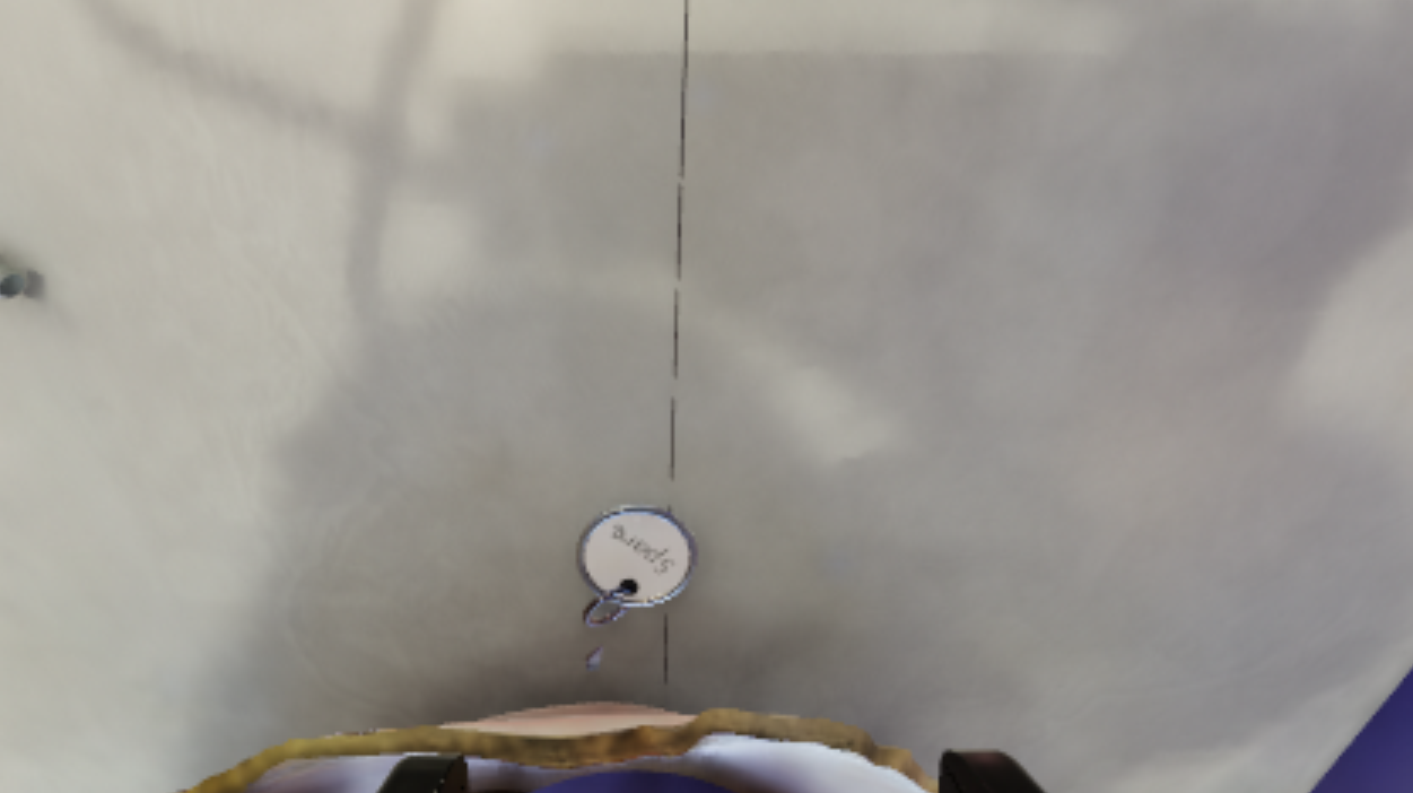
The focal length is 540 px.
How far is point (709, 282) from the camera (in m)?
0.110
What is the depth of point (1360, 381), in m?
0.121
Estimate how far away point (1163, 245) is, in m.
0.109
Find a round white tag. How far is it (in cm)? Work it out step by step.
Position in the image: (618, 547)
Opposite edges: (583, 576), (690, 532)
Apparent size = √((690 − 583)² + (576 − 532)²) = 116 px
Real size ≈ 3.1 cm
Distance = focal length × real size ÷ apparent size = 540 × 3.1 ÷ 116 = 14.4 cm
